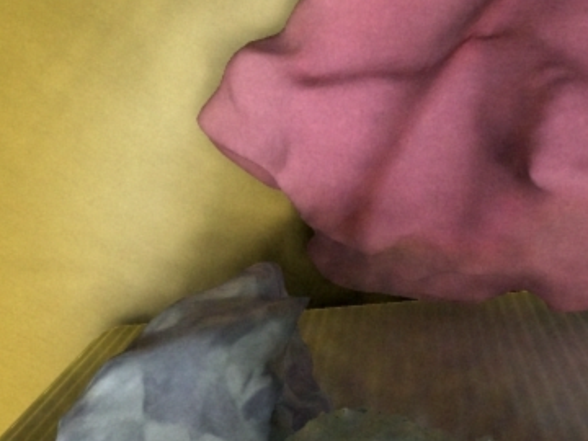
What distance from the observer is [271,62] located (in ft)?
0.893

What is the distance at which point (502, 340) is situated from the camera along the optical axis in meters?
0.262

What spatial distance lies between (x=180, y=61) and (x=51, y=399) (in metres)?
0.147

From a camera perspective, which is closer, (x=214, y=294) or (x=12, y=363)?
(x=214, y=294)

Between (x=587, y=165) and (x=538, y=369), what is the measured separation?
82mm

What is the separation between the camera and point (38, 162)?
324 millimetres

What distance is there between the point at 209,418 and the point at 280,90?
0.142 meters

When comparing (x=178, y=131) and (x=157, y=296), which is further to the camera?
(x=157, y=296)

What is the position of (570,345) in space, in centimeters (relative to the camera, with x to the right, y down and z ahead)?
(10.8, 4.9, 24.8)

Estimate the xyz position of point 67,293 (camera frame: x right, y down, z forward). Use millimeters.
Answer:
(-108, 36, 345)

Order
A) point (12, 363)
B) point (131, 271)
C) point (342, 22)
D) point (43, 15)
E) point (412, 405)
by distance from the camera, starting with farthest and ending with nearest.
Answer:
point (12, 363) > point (131, 271) > point (43, 15) > point (342, 22) > point (412, 405)

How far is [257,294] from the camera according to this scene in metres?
0.206

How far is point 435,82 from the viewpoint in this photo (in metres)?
0.234

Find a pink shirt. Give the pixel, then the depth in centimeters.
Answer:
(525, 98), 20.5 centimeters

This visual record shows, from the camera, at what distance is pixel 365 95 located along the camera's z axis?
0.259 meters

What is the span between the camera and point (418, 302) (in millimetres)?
307

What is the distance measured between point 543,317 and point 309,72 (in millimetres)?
141

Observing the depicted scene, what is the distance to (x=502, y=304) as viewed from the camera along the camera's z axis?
292 millimetres
